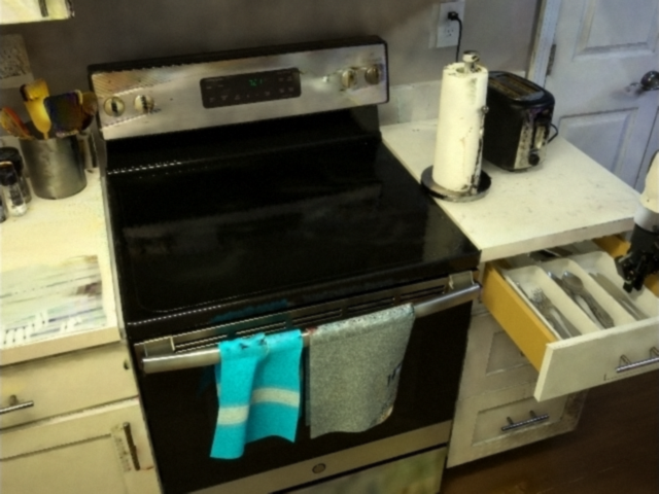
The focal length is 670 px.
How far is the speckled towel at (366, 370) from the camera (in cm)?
155.4
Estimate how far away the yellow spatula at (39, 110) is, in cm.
146.9
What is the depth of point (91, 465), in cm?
144.7
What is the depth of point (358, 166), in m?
1.749
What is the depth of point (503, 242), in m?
1.468
